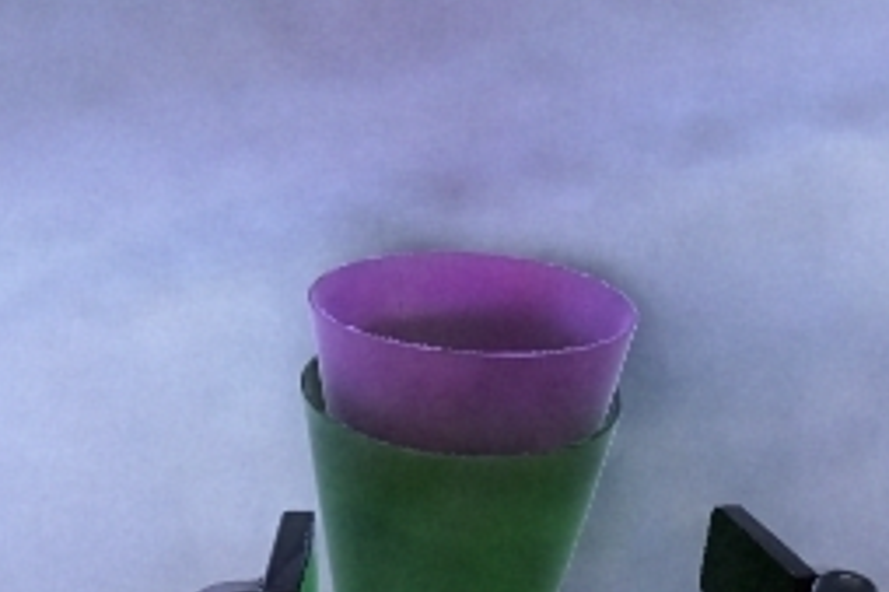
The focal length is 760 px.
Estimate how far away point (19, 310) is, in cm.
26.6
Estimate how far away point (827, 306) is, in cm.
18.0
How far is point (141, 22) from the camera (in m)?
0.093
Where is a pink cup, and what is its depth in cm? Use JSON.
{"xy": [467, 317], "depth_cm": 21.2}
